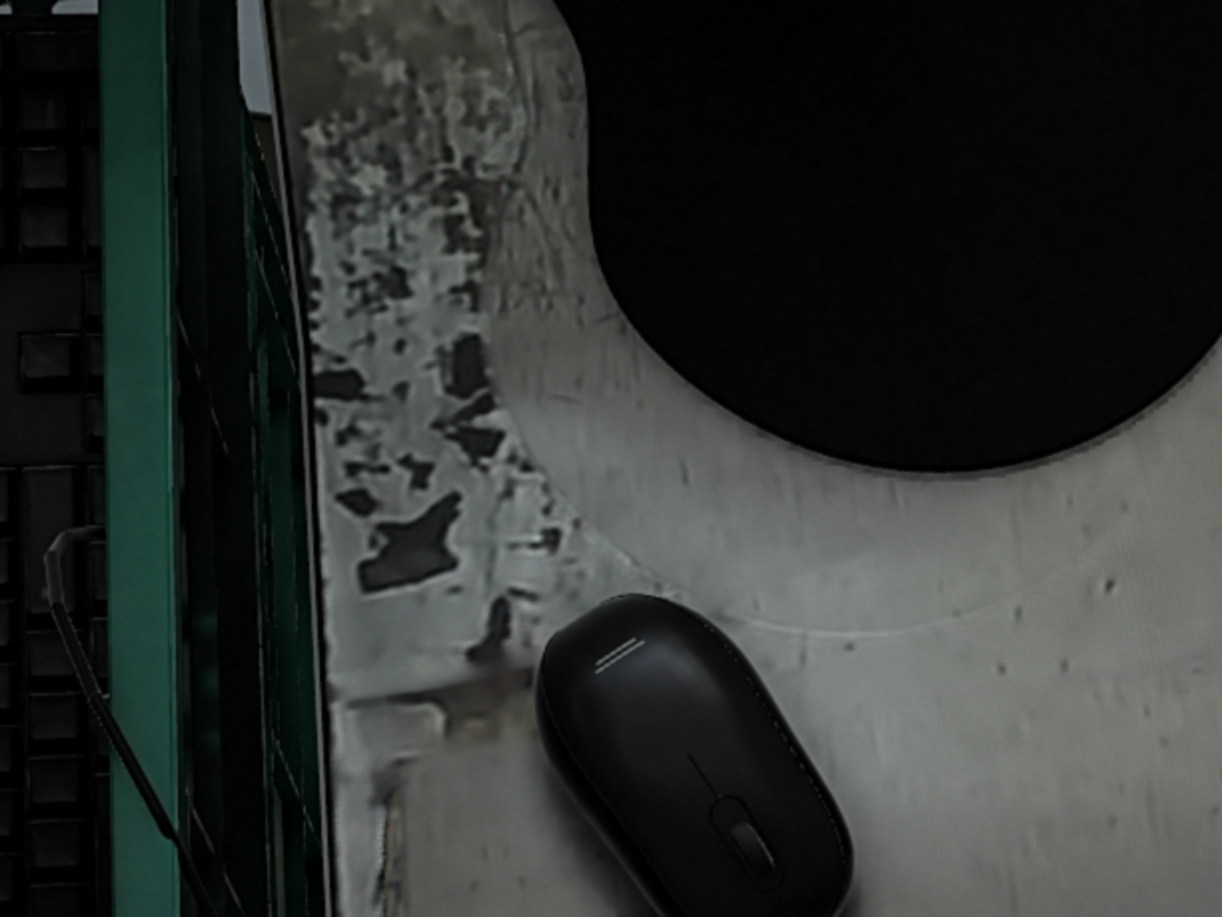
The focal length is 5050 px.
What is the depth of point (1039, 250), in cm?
137.1
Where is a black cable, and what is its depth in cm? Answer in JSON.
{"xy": [58, 546], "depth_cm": 130.6}
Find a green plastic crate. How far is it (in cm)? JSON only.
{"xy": [192, 488], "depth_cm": 142.7}
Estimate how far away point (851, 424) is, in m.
1.356
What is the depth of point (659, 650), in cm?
130.4
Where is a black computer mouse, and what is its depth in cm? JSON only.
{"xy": [679, 796], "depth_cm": 129.2}
